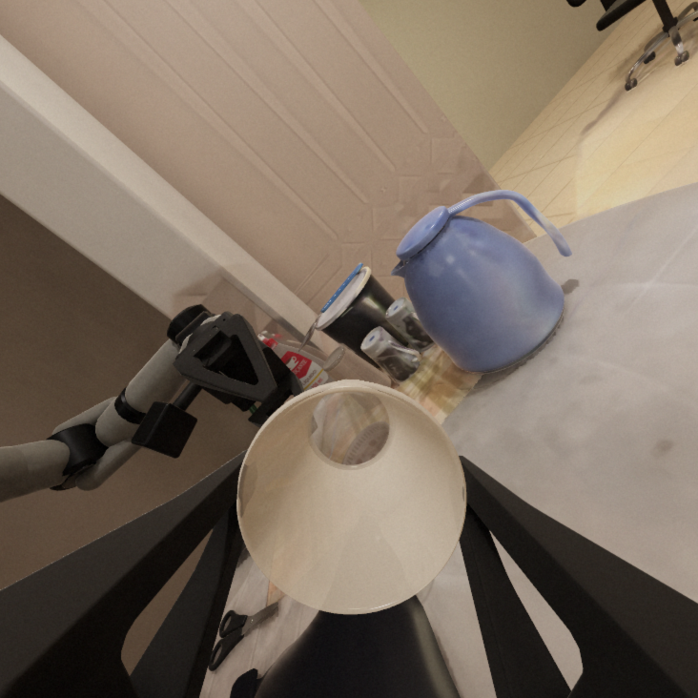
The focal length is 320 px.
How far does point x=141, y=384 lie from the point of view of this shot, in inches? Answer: 18.1 in
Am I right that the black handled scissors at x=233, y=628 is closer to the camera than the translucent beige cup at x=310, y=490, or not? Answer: No
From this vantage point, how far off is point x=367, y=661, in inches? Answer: 8.0 in
